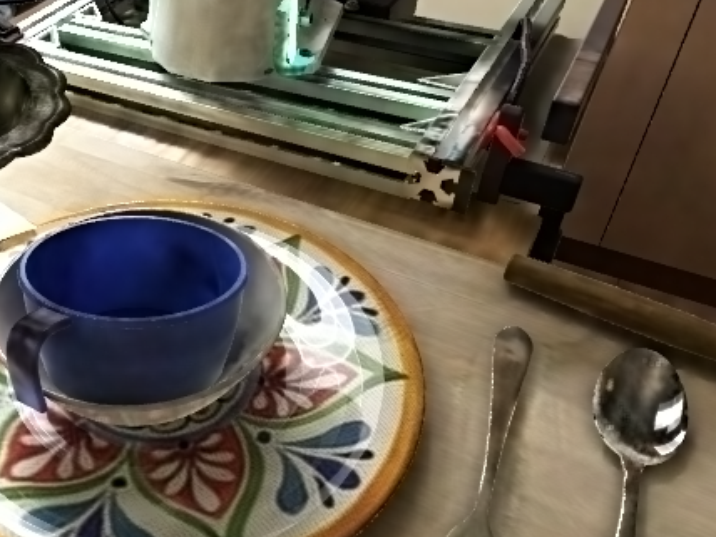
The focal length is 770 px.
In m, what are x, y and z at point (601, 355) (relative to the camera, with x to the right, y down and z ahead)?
(0.122, 0.045, 0.460)

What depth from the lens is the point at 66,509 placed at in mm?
315

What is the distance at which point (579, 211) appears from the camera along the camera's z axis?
1935 mm

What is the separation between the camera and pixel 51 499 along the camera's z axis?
31.7 cm

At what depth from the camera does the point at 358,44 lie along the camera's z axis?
82.9cm

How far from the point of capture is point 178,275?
1.308ft

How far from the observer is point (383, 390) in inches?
15.43

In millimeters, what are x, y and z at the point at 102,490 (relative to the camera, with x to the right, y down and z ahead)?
(-115, 100, 331)

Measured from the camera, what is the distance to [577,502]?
384 mm

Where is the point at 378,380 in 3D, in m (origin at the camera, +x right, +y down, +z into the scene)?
(0.006, 0.055, 0.397)

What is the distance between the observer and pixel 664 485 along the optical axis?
1.312 feet

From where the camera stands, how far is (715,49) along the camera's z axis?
1645 millimetres
